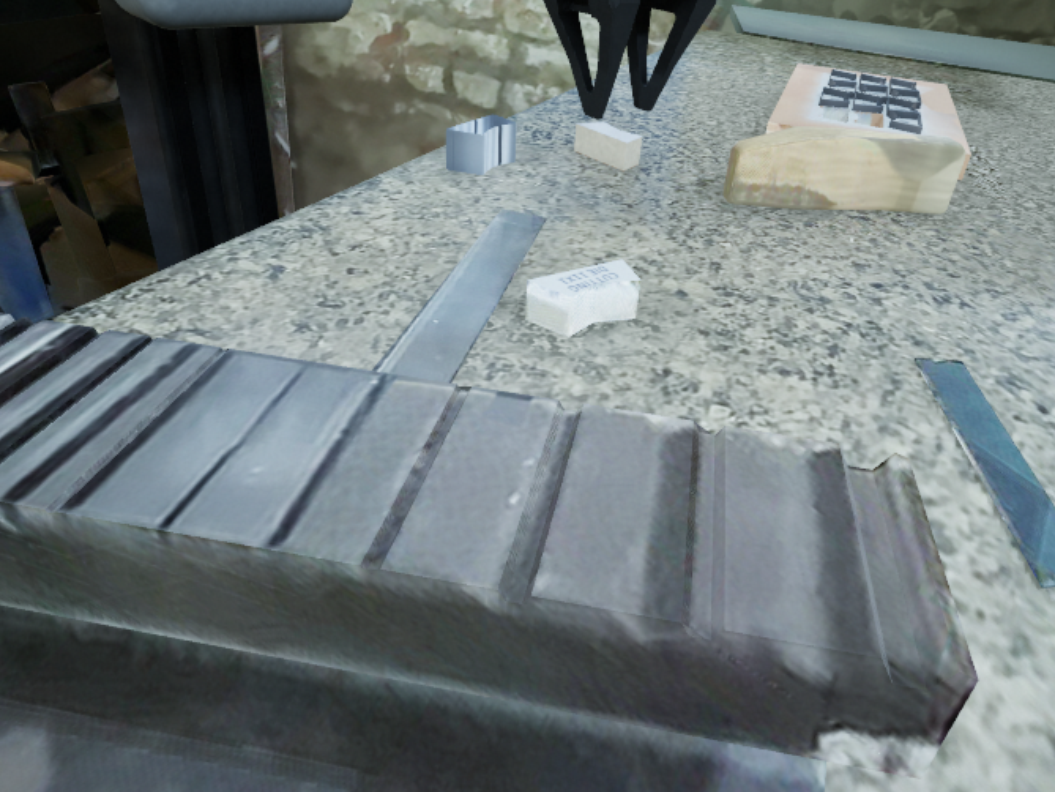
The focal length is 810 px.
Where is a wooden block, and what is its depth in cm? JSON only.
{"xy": [883, 183], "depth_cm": 48.3}
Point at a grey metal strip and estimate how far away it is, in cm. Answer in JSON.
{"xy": [492, 270], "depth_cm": 37.4}
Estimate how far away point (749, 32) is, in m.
1.035
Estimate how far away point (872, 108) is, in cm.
63.5
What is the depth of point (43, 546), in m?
0.134
